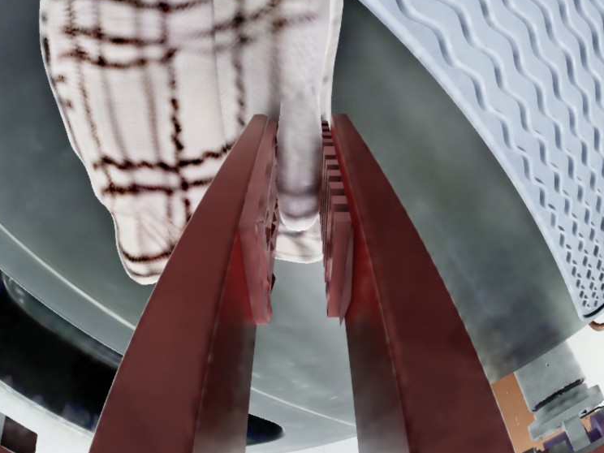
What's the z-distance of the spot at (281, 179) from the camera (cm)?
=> 6.1
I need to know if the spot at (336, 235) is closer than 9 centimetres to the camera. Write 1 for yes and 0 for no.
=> 1
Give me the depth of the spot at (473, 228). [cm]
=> 14.8
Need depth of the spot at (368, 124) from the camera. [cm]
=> 11.6
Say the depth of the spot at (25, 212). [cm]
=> 13.3
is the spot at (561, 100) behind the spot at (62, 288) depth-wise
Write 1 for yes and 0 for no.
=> 0
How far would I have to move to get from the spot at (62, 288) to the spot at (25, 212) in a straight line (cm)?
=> 6.4
